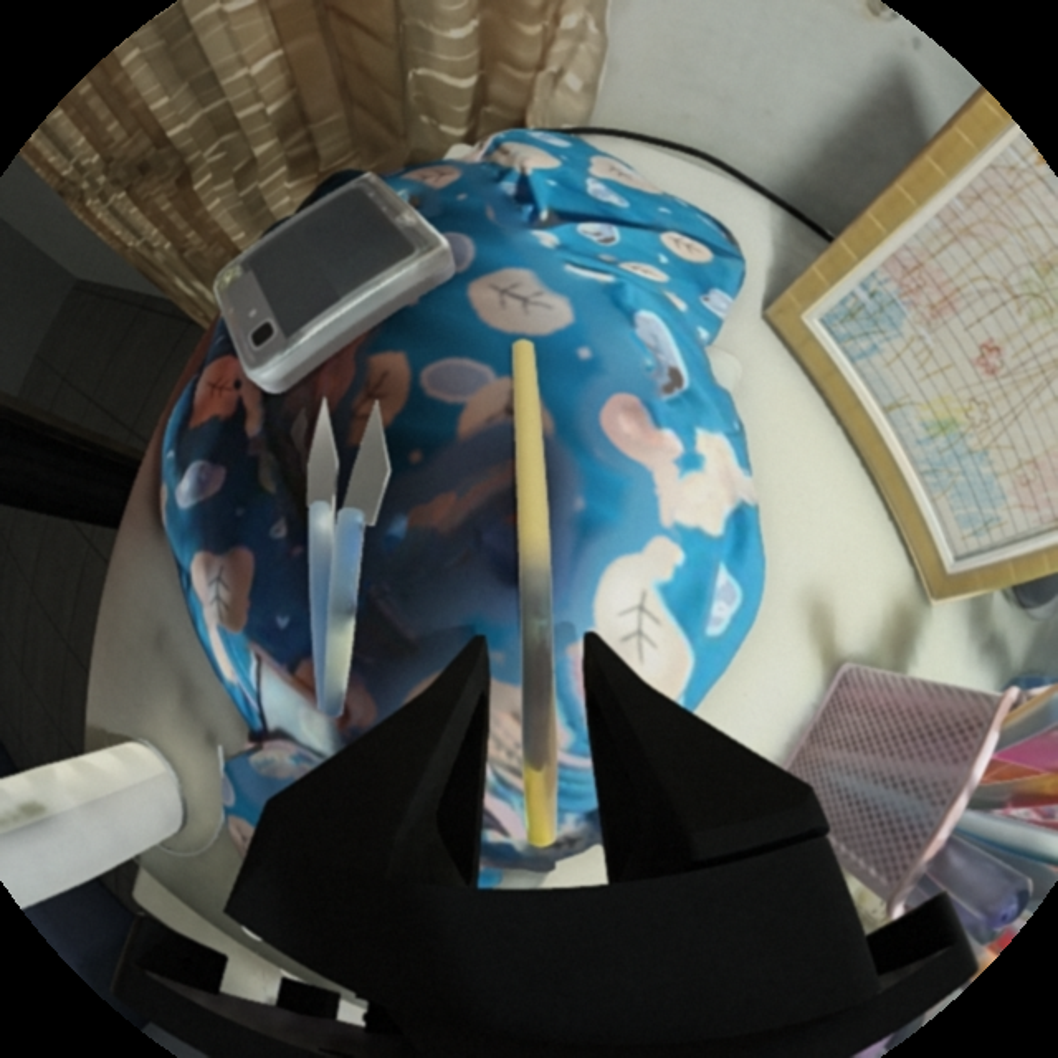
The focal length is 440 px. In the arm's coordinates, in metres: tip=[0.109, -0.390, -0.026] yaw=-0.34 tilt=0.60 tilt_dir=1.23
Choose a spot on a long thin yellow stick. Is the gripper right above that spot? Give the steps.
Long thin yellow stick: at (533, 635)
Spot straight below the gripper: (535, 649)
Error right in the image ≈ -0.001 m
Error up in the image ≈ 0.004 m
Image right, in the arm's axes = (cos(yaw), sin(yaw)) = (cos(-0.34), sin(-0.34)) = (0.943, -0.333)
Image up, in the arm's axes = (-sin(yaw), cos(yaw)) = (0.333, 0.943)
Move = error right × image right + error up × image up = -0.001 × (0.943, -0.333) + 0.004 × (0.333, 0.943) = (0.000, 0.004) m
Target = tip + move = (0.109, -0.390) + (0.000, 0.004) = (0.109, -0.386) m
Length of the move = √(0.000² + 0.004²) = 0.004 m
Lined up (within 0.02 m)? 0.004 < 0.02, so yes
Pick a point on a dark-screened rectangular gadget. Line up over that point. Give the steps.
Dark-screened rectangular gadget: at (331, 286)
Spot straight below the gripper: (535, 649)
Error right in the image ≈ -0.067 m
Error up in the image ≈ 0.121 m
Image right, in the arm's axes = (cos(yaw), sin(yaw)) = (cos(-0.34), sin(-0.34)) = (0.943, -0.333)
Image up, in the arm's axes = (-sin(yaw), cos(yaw)) = (0.333, 0.943)
Move = error right × image right + error up × image up = -0.067 × (0.943, -0.333) + 0.121 × (0.333, 0.943) = (-0.023, 0.136) m
Target = tip + move = (0.109, -0.390) + (-0.023, 0.136) = (0.086, -0.254) m
Length of the move = √((-0.023)² + 0.136²) = 0.138 m
Lined up before the move (within 0.02 m)? 0.138 ≥ 0.02, so no
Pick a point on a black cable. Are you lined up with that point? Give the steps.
Black cable: at (696, 152)
Spot straight below the gripper: (535, 649)
Error right in the image ≈ 0.119 m
Error up in the image ≈ 0.284 m
Image right, in the arm's axes = (cos(yaw), sin(yaw)) = (cos(-0.34), sin(-0.34)) = (0.943, -0.333)
Image up, in the arm's axes = (-sin(yaw), cos(yaw)) = (0.333, 0.943)
Move = error right × image right + error up × image up = 0.119 × (0.943, -0.333) + 0.284 × (0.333, 0.943) = (0.207, 0.228) m
Target = tip + move = (0.109, -0.390) + (0.207, 0.228) = (0.316, -0.162) m
Length of the move = √(0.207² + 0.228²) = 0.308 m
Lined up (within 0.02 m)? 0.308 ≥ 0.02, so no
